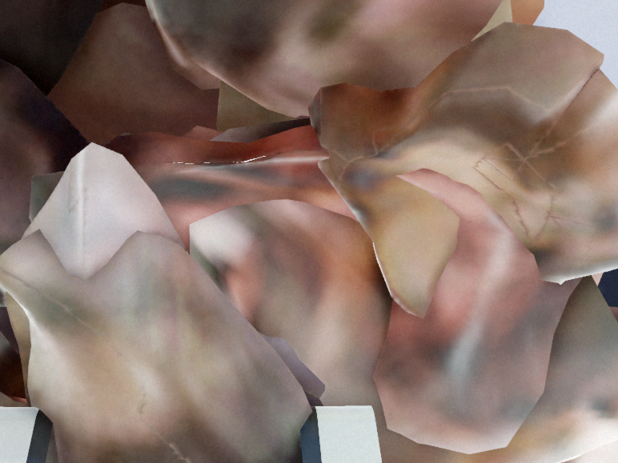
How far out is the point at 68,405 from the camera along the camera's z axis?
0.095 meters

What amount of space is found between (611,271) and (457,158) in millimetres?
170

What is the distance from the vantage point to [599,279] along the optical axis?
0.162 m

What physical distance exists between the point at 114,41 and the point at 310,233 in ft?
0.167

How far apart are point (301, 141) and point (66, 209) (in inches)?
1.85

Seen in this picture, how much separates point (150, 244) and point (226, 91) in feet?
0.226

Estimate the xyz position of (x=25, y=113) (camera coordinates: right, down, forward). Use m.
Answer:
(-0.038, -0.016, 0.158)

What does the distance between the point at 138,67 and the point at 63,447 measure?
84 millimetres

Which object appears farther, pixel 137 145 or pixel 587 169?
pixel 137 145

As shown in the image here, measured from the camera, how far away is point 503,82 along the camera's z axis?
11.4 centimetres

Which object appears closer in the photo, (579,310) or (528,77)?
(528,77)

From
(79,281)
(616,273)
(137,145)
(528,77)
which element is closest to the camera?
(79,281)

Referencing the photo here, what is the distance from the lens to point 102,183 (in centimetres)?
8.6

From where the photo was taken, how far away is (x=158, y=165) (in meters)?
0.134

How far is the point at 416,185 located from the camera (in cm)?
13.1

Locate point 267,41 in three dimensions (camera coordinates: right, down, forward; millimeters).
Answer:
(-5, -21, 132)

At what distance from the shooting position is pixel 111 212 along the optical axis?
3.45 inches

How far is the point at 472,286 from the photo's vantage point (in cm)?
13.7

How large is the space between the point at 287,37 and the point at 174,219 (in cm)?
2.5

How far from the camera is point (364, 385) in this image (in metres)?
0.145

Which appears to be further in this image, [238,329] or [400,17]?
[400,17]

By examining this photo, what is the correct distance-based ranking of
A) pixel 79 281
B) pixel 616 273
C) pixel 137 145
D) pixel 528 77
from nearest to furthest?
pixel 79 281 < pixel 528 77 < pixel 137 145 < pixel 616 273

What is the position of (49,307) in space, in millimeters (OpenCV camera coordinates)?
(-20, 6, 89)
